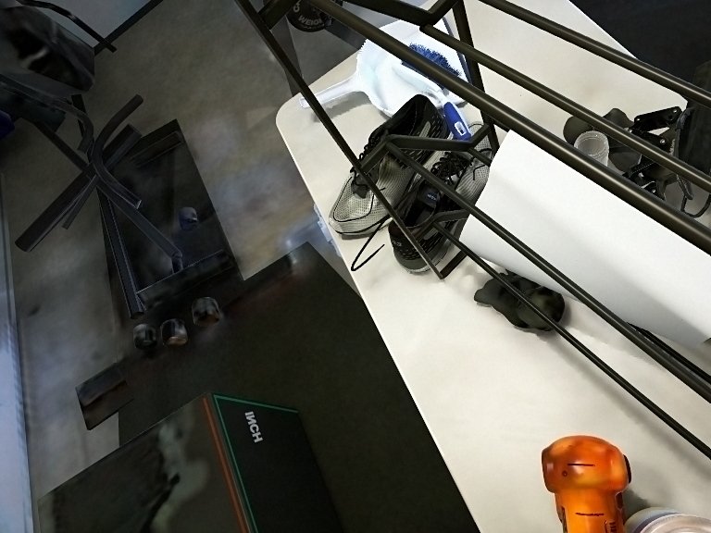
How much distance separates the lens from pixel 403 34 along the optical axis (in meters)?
1.059

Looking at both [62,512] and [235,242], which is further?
[235,242]

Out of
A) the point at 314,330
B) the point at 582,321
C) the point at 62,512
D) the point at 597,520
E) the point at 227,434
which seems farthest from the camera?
the point at 314,330

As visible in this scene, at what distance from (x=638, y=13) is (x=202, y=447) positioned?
2.062 m

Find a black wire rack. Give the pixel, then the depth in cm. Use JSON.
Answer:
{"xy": [449, 80], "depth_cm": 28.3}

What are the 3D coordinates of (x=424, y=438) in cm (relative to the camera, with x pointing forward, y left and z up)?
(160.2, -21.8, -54.2)

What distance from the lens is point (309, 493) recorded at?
154.3 cm

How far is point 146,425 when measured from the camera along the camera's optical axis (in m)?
2.035

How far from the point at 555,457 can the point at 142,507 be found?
4.003 ft

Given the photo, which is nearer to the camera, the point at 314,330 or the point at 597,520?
the point at 597,520

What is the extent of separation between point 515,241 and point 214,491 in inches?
44.31

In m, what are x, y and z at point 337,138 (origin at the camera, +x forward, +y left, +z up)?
(0.487, 0.017, 0.123)

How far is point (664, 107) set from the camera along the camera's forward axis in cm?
80.9

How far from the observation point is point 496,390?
2.492ft

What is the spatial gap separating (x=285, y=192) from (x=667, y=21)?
155.7 centimetres

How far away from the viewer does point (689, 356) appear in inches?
26.76

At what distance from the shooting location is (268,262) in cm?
210.2

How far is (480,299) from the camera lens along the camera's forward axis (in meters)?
0.794
